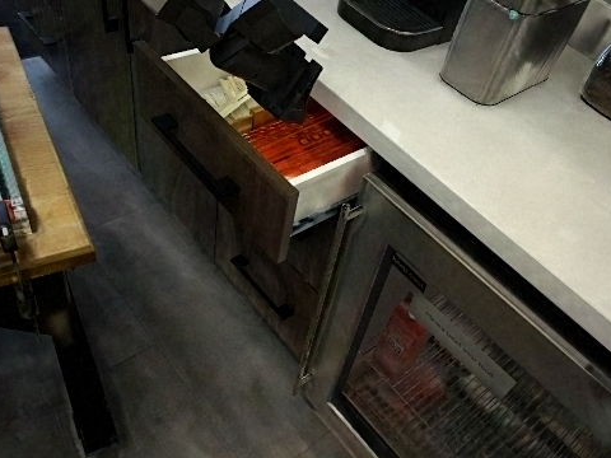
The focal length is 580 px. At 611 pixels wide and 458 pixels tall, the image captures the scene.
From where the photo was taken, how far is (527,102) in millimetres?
1024

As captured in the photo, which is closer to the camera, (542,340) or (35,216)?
(542,340)

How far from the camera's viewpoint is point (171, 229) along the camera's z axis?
1.837 metres

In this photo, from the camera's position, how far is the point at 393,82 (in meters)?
0.997

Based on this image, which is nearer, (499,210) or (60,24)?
(499,210)

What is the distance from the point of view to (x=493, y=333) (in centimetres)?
82.1

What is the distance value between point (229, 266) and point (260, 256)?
197 mm

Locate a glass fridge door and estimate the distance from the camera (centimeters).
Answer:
[458, 378], 93.5 centimeters

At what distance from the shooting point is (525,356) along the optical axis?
0.789m

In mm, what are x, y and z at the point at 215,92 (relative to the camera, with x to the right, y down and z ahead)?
(-175, -268, 1150)

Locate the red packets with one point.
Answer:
(349, 138)

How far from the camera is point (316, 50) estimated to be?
1.026 metres

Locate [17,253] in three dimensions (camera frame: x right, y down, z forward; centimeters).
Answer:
(-39.2, 3.4, 81.8)

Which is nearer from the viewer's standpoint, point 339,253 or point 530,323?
point 530,323

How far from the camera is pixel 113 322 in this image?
1585mm

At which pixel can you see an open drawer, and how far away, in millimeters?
(238,187), 933 millimeters

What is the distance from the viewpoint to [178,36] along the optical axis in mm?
1312

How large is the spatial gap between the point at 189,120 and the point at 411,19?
456 millimetres

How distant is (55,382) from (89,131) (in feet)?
3.178

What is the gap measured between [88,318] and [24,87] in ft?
2.354
